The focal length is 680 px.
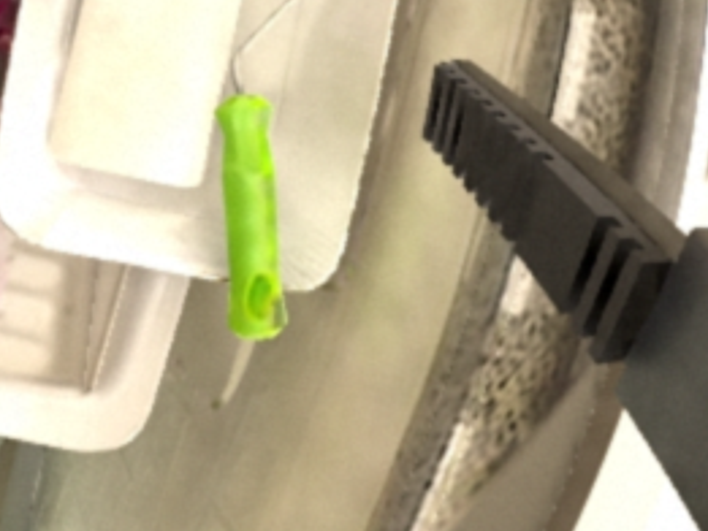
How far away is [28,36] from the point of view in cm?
25.3

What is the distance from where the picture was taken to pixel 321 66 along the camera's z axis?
34.6 centimetres

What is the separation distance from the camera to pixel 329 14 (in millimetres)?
344

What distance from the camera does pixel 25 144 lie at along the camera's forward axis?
271mm

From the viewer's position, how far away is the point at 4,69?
331 millimetres

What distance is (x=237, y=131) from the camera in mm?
289

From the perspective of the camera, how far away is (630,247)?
63 millimetres

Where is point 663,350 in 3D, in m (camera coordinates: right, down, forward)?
(0.030, 0.008, 0.061)

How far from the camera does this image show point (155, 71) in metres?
0.292

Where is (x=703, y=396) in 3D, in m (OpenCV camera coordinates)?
(0.032, 0.012, 0.055)

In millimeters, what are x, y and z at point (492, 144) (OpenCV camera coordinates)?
(18, -15, 85)

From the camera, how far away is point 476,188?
9.1 centimetres
